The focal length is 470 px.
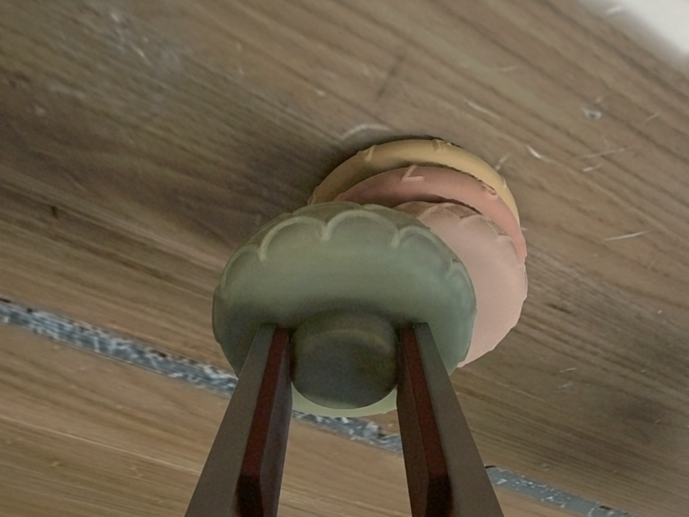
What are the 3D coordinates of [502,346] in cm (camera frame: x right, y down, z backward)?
(8.5, 4.7, -25.4)

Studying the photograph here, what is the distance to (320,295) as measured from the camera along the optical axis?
4.14 inches

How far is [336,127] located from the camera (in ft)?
0.601

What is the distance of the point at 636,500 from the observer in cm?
34.8

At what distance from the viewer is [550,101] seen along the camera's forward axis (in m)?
0.178

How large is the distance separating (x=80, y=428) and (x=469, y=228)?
27.4cm

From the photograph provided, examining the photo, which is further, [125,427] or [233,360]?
[125,427]

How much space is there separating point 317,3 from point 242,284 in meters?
0.106

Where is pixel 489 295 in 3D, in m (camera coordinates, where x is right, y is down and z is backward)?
(0.050, 0.013, -0.163)

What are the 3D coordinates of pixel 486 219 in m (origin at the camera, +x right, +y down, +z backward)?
(0.047, -0.013, -0.157)

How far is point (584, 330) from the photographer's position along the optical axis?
0.247m

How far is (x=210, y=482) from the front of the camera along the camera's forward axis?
0.232 feet

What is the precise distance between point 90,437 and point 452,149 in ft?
0.923

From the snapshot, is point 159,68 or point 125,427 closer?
point 159,68

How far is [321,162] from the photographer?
0.628 feet

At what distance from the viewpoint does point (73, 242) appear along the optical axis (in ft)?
0.699

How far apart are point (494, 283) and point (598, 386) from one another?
16.1 centimetres

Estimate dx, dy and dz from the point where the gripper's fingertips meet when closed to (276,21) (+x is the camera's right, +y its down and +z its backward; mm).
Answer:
(-23, -107, -46)

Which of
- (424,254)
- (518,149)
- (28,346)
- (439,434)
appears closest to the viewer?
(439,434)

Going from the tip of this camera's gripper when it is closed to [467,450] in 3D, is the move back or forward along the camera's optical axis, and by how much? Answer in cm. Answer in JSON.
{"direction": "back", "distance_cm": 3.9}

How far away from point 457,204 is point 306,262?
0.075 m

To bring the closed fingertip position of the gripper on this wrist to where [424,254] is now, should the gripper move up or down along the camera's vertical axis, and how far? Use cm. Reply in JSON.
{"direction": "up", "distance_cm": 2.7}

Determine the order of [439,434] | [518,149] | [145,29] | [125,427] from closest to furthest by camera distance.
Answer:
[439,434] → [145,29] → [518,149] → [125,427]

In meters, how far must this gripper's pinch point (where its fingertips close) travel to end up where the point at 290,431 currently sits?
0.202

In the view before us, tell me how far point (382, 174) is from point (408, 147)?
0.054ft

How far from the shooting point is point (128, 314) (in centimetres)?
23.9

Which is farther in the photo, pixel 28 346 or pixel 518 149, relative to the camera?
pixel 28 346
